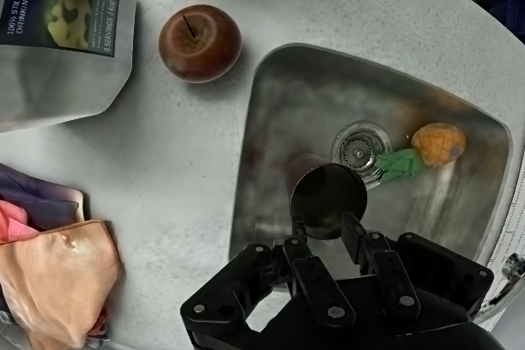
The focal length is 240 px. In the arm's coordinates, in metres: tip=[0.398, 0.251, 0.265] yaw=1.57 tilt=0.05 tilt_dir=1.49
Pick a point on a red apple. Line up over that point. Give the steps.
Red apple: at (196, 49)
Spot straight below the gripper: (289, 165)
Error right in the image ≈ -0.082 m
Error up in the image ≈ 0.129 m
Image right, in the arm's axes = (cos(yaw), sin(yaw)) = (cos(1.57), sin(1.57)) = (0.001, 1.000)
Image up, in the arm's axes = (-sin(yaw), cos(yaw)) = (-1.000, 0.001)
Move = error right × image right + error up × image up = -0.082 × (0.001, 1.000) + 0.129 × (-1.000, 0.001) = (-0.129, -0.082) m
Goal = tip + move = (0.398, 0.251) + (-0.129, -0.082) = (0.269, 0.169) m
Distance to move = √((-0.129)² + (-0.082)²) = 0.153 m
Lined up already (within 0.02 m)? 0.153 ≥ 0.02, so no
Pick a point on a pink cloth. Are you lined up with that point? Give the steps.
Pink cloth: at (9, 217)
Spot straight below the gripper: (289, 165)
Error right in the image ≈ -0.404 m
Error up in the image ≈ -0.005 m
Image right, in the arm's axes = (cos(yaw), sin(yaw)) = (cos(1.57), sin(1.57)) = (0.001, 1.000)
Image up, in the arm's axes = (-sin(yaw), cos(yaw)) = (-1.000, 0.001)
Move = error right × image right + error up × image up = -0.404 × (0.001, 1.000) + (-0.005) × (-1.000, 0.001) = (0.005, -0.404) m
Goal = tip + move = (0.398, 0.251) + (0.005, -0.404) = (0.403, -0.153) m
Distance to move = √(0.005² + (-0.404)²) = 0.404 m
Lined up (within 0.02 m)? 0.404 ≥ 0.02, so no
